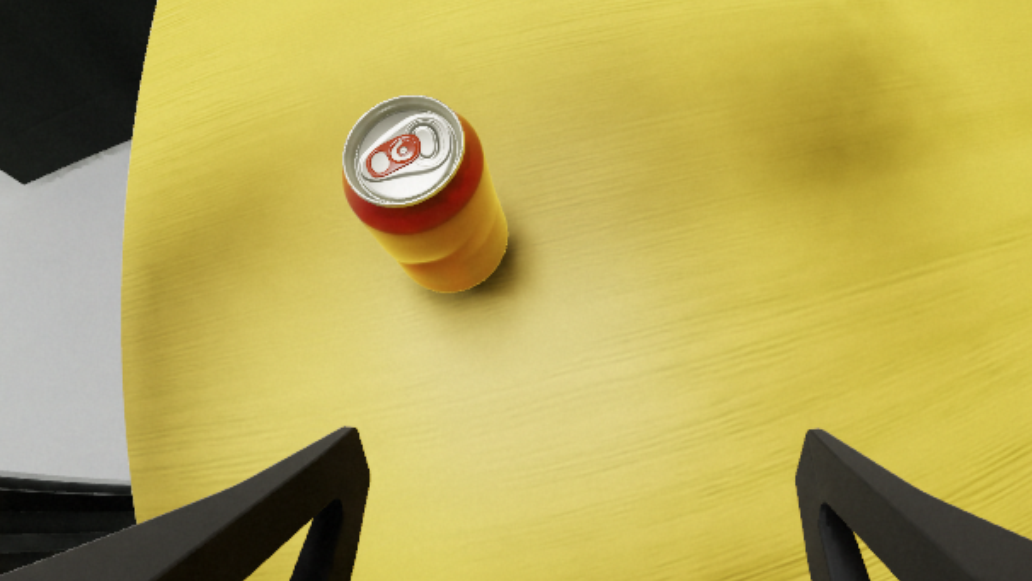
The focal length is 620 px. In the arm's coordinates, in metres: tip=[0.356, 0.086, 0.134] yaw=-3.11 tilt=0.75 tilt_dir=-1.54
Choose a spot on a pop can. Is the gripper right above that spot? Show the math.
Pop can: at (421, 210)
Spot straight below the gripper: (591, 459)
Error right in the picture: about -0.069 m
Error up in the picture: about 0.097 m
Picture right, in the arm's axes = (cos(yaw), sin(yaw)) = (cos(-3.11), sin(-3.11)) = (-1.000, -0.032)
Picture up, in the arm's axes = (-sin(yaw), cos(yaw)) = (0.032, -1.000)
Move = error right * picture right + error up * picture up = -0.069 * (-1.000, -0.032) + 0.097 * (0.032, -1.000) = (0.072, -0.095) m
Goal = tip + move = (0.356, 0.086) + (0.072, -0.095) = (0.428, -0.009) m
Distance to move = sqrt(0.072^2 + (-0.095)^2) = 0.119 m
Lined up (within 0.02 m)? 0.119 >= 0.02, so no
